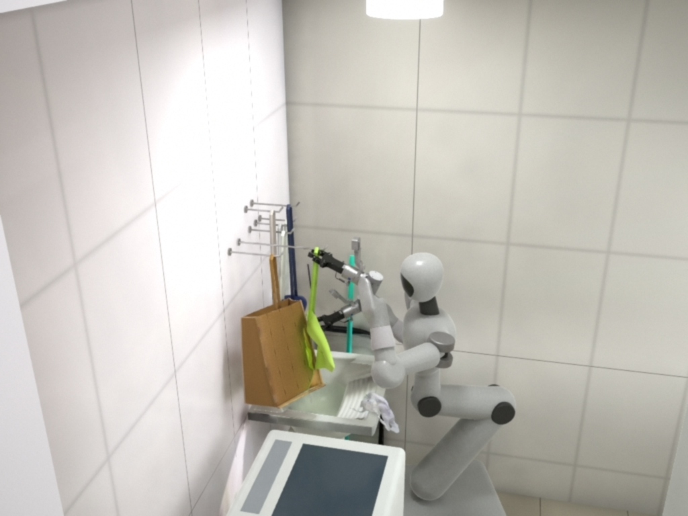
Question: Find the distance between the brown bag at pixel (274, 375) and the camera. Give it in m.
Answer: 2.90

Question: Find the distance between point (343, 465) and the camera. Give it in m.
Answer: 2.73

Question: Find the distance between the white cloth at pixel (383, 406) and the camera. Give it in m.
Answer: 3.26

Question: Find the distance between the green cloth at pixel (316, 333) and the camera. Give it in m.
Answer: 3.04

